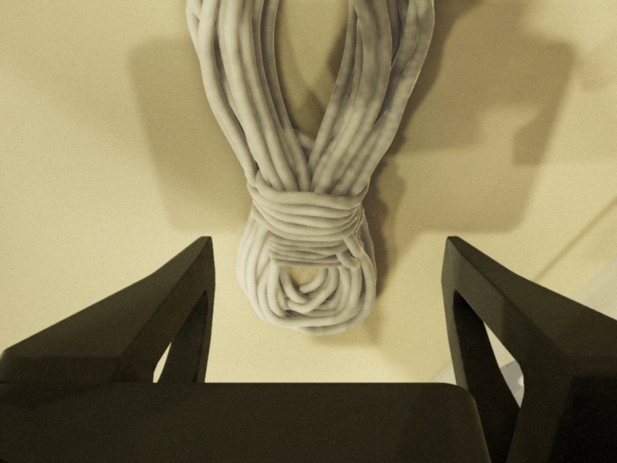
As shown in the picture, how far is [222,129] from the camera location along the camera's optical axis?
7.33 inches

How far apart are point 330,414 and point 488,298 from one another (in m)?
0.055

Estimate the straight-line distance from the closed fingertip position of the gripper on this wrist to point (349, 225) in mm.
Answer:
24

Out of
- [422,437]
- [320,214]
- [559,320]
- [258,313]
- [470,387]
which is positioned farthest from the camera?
[258,313]

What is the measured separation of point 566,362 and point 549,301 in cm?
2.5

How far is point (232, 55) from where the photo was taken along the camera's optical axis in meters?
0.158

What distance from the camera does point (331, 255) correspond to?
21.3 centimetres

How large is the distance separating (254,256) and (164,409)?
0.409 ft

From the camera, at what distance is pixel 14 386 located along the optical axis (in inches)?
3.84

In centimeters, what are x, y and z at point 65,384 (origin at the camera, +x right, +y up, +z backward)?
(-3.4, -2.1, -9.8)

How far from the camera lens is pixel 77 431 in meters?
0.094

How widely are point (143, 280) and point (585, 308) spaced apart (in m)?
0.082

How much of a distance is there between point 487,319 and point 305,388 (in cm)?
5.6

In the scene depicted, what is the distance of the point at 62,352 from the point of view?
103mm

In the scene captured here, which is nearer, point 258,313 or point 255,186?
point 255,186

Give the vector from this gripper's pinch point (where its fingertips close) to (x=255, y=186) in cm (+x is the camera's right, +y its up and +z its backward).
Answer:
(-2.0, 1.9, -1.7)

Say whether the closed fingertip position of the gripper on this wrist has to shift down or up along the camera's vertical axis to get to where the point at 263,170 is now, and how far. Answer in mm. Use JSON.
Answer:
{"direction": "up", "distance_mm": 23}

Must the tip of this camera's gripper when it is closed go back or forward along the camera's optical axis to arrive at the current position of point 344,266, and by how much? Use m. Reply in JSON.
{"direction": "forward", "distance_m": 0.043}

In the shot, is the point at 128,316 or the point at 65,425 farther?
the point at 128,316

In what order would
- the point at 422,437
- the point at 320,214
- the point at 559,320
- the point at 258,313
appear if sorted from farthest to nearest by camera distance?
the point at 258,313 > the point at 320,214 > the point at 559,320 > the point at 422,437

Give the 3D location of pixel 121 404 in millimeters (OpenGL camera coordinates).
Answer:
(-26, -24, -96)

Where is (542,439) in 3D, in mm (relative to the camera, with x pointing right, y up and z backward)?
(38, -33, -112)

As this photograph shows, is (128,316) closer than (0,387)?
No

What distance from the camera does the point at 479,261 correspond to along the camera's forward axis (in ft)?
0.494

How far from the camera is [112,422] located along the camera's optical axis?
0.310 feet

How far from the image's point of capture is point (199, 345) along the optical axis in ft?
0.528

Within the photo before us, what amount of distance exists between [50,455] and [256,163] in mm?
116
